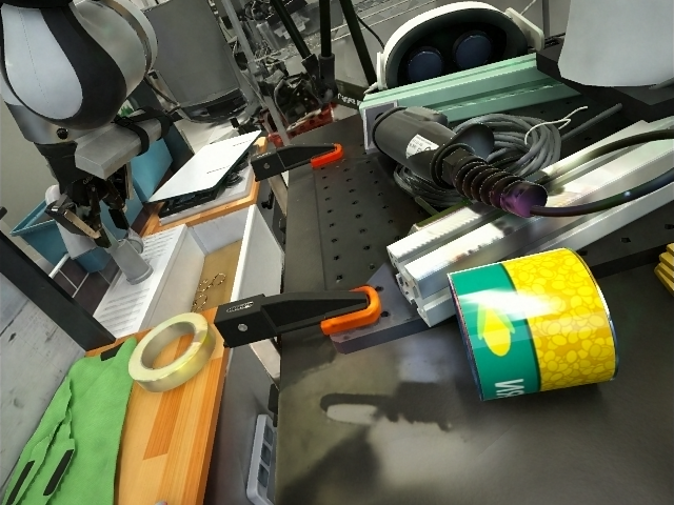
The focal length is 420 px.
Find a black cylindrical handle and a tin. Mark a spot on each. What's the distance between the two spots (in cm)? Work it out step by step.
Black cylindrical handle: pixel (422, 146), depth ≈ 30.8 cm
Tin: pixel (518, 303), depth ≈ 17.8 cm
Gap across the image ≈ 10.1 cm
Depth gap = 30.8 - 17.8 = 13.0 cm
Total distance = √(gap across the image² + depth gap²) = √(10.1² + 13.0²) = 16.5 cm
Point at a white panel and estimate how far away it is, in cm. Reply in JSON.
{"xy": [193, 176], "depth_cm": 99.7}
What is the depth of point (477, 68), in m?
0.449
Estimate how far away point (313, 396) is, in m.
0.252
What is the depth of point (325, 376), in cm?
26.0
